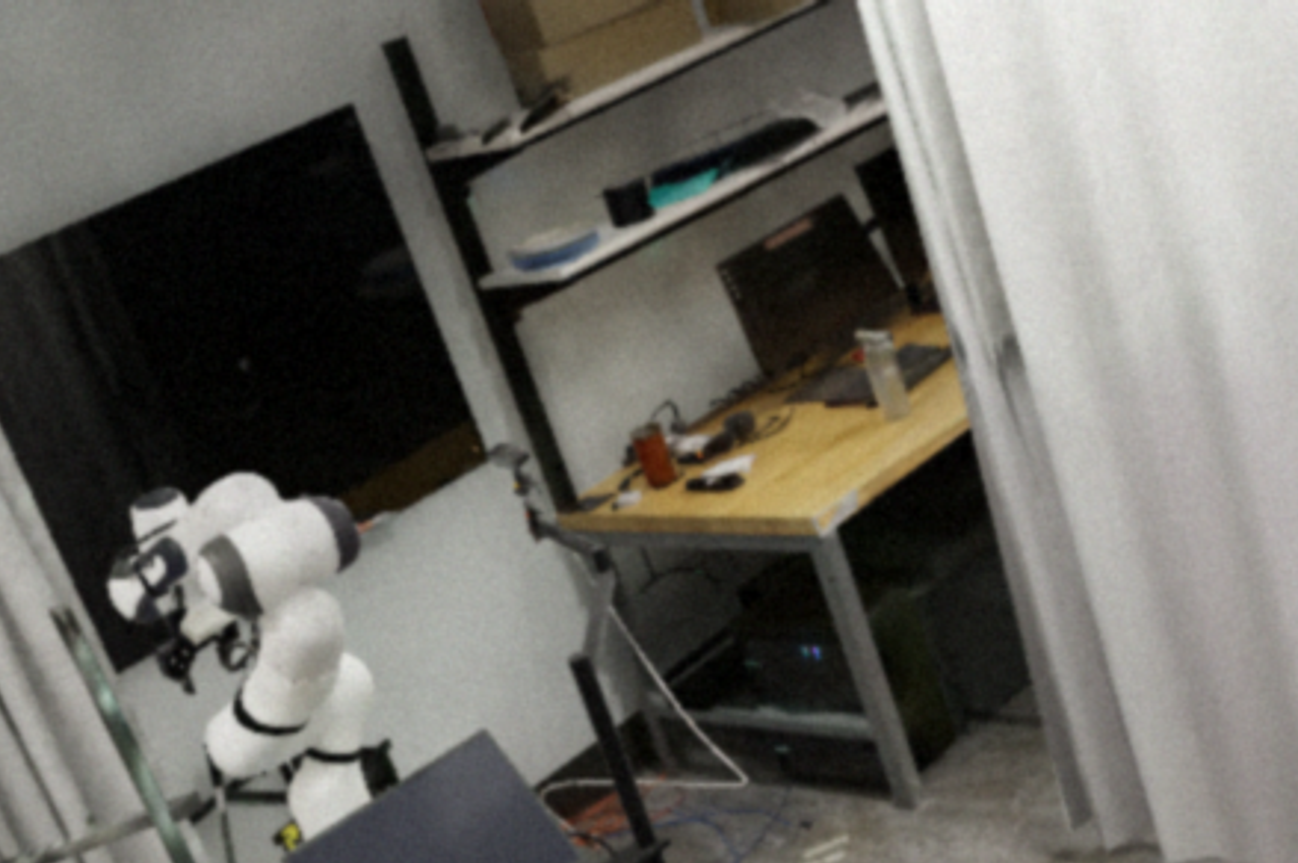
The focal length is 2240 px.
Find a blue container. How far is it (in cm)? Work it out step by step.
Pixel: (530, 255)
Edge pixels: (511, 265), (600, 229)
Apparent size = √((600 − 511)² + (265 − 229)²) = 96 px
True size ≈ 22.3 cm
Distance = focal length × true size / apparent size = 2240 × 22.3 / 96 = 520.3 cm
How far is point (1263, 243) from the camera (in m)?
3.93
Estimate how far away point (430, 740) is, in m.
5.46
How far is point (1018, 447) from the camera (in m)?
4.57
